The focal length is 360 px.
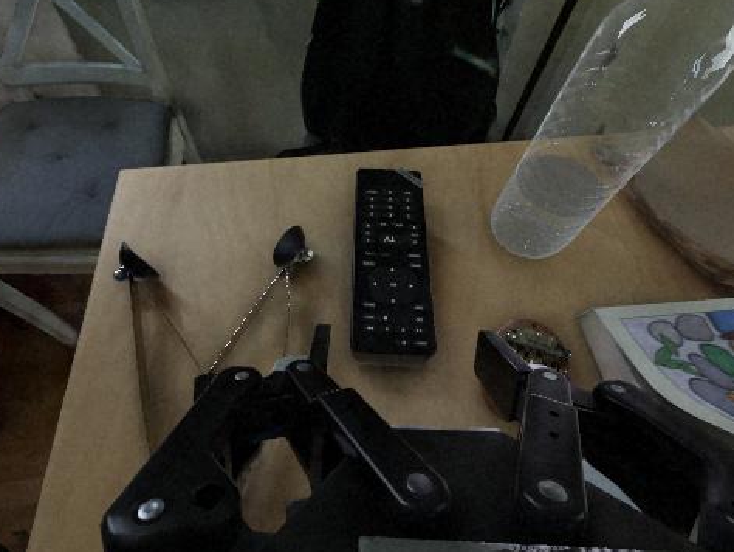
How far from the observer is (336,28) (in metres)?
0.613

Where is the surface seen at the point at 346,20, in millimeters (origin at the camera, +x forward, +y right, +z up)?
(601, -39, 426)

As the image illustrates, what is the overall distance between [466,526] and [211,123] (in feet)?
4.040

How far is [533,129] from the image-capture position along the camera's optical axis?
1273 millimetres

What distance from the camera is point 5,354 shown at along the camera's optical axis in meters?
0.923

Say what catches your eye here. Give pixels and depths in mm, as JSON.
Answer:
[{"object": "bottle", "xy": [688, 61], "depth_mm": 162}, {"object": "white chair", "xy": [53, 224], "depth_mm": 588}, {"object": "black remote", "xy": [400, 250], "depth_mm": 263}]

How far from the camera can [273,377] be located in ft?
0.389

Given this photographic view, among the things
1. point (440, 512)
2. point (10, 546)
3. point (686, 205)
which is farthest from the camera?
point (10, 546)

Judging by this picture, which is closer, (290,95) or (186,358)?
(186,358)

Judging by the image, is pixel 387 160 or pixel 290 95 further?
pixel 290 95

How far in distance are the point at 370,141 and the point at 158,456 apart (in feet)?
2.172

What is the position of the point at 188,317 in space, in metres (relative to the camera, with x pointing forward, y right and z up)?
(0.254, -0.131, -0.030)

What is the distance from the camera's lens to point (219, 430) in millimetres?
85

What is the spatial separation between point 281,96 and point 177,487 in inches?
45.13

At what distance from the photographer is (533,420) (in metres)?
0.090

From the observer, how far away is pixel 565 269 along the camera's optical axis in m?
0.299

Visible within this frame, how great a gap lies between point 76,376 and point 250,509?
14.5cm

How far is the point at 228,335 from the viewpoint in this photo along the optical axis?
0.820ft
